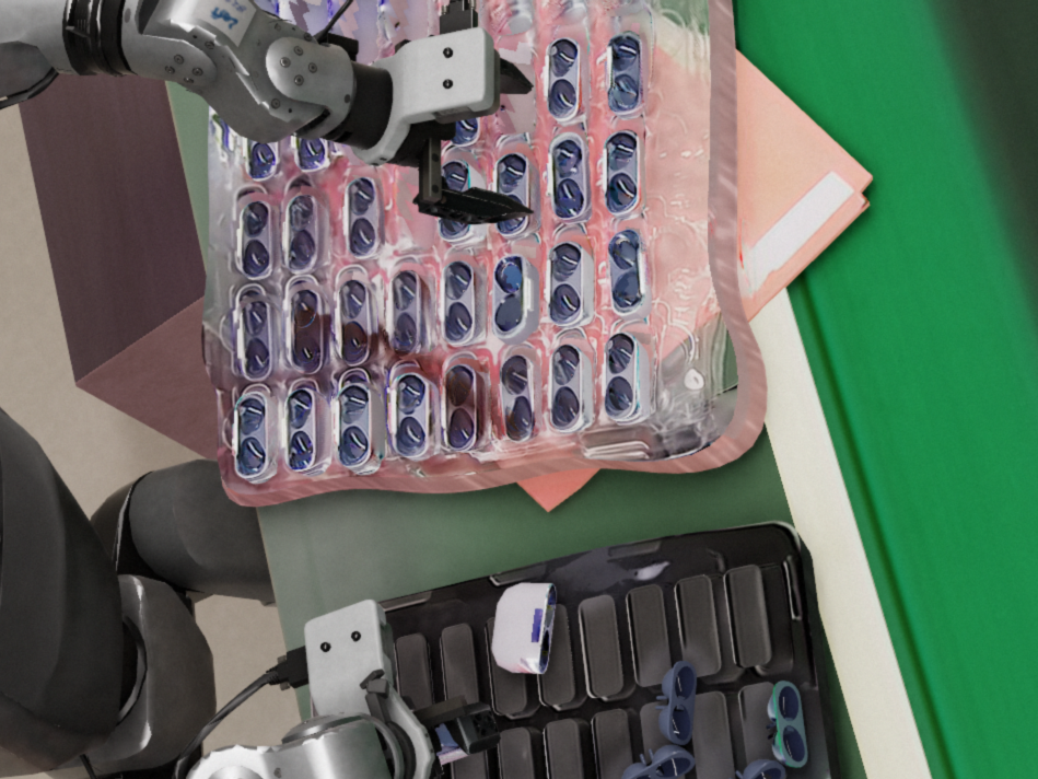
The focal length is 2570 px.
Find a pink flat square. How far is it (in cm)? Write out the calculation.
Pixel: (804, 218)
Endpoints: (737, 186), (868, 185)
Span in pixels = √((868 - 737)² + (186 - 185)²) = 131 px
Real span ≈ 8.6 cm
Distance from the camera = focal length × real span / span in pixels = 2570 × 8.6 / 131 = 168.7 cm
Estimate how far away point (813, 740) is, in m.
1.501
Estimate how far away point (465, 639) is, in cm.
160.0
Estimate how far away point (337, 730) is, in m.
1.365
